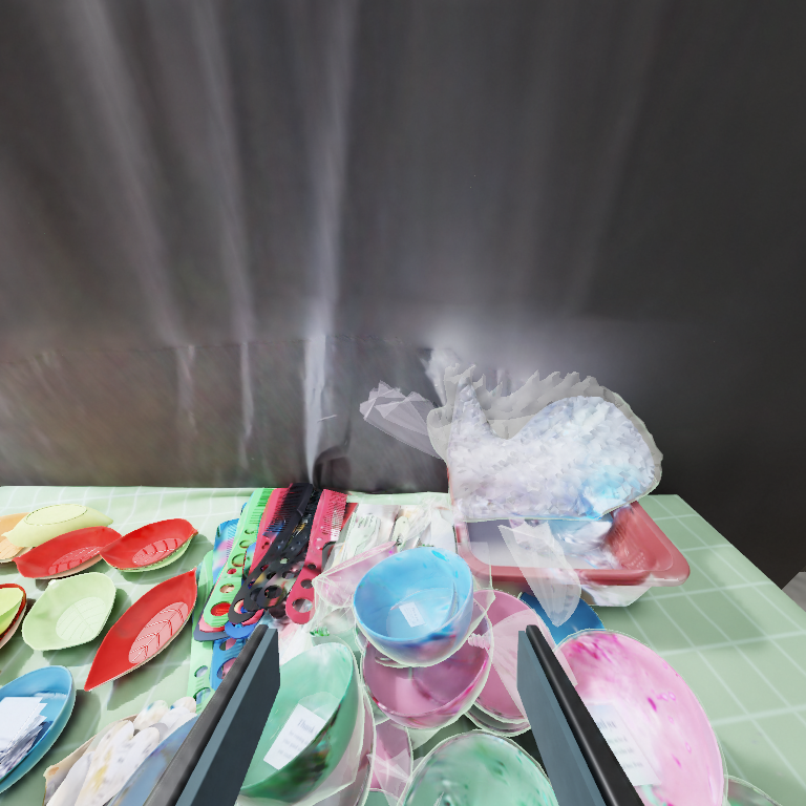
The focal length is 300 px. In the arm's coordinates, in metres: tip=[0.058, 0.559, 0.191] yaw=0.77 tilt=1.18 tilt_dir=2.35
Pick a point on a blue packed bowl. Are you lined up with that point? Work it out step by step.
Blue packed bowl: pixel (416, 627)
Going straight down, the gripper lands at: (404, 750)
Error right in the picture ≈ 0.008 m
Error up in the picture ≈ 0.041 m
Picture right, in the arm's axes = (cos(yaw), sin(yaw)) = (cos(0.77), sin(0.77)) = (0.718, 0.696)
Picture up, in the arm's axes = (-sin(yaw), cos(yaw)) = (-0.696, 0.718)
Move = error right · picture right + error up · picture up = 0.008 · (0.718, 0.696) + 0.041 · (-0.696, 0.718) = (-0.023, 0.035) m
New position = tip + move = (0.058, 0.559) + (-0.023, 0.035) = (0.035, 0.594) m
Length of the move = √((-0.023)² + 0.035²) = 0.042 m
Lined up (within 0.02 m)? 0.042 ≥ 0.02, so no
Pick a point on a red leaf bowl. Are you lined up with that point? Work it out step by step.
Red leaf bowl: pixel (152, 614)
Going straight down, the gripper lands at: (404, 750)
Error right in the picture ≈ -0.291 m
Error up in the picture ≈ 0.139 m
Picture right, in the arm's axes = (cos(yaw), sin(yaw)) = (cos(0.77), sin(0.77)) = (0.718, 0.696)
Picture up, in the arm's axes = (-sin(yaw), cos(yaw)) = (-0.696, 0.718)
Move = error right · picture right + error up · picture up = -0.291 · (0.718, 0.696) + 0.139 · (-0.696, 0.718) = (-0.306, -0.103) m
New position = tip + move = (0.058, 0.559) + (-0.306, -0.103) = (-0.248, 0.456) m
Length of the move = √((-0.306)² + (-0.103)²) = 0.323 m
Lined up (within 0.02 m)? 0.323 ≥ 0.02, so no
